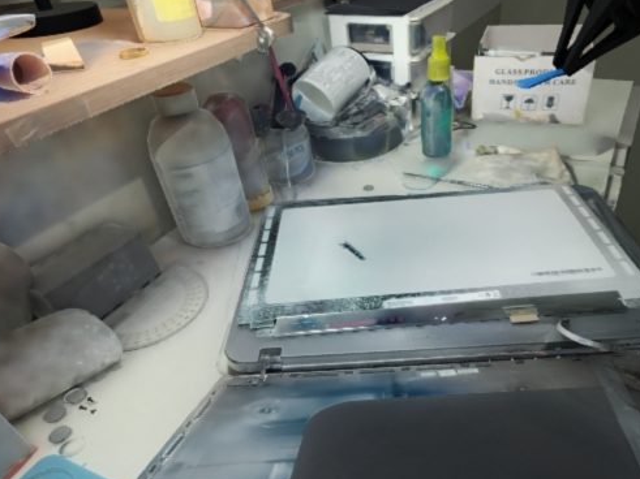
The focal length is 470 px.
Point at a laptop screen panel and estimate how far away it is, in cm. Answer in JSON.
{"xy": [538, 266], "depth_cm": 43.6}
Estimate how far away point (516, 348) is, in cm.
37.1
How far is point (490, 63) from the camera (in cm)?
70.5
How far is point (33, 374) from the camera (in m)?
0.358
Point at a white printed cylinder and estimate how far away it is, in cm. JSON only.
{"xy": [355, 72], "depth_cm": 65.7}
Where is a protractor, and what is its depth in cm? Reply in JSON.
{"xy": [130, 320], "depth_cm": 43.8}
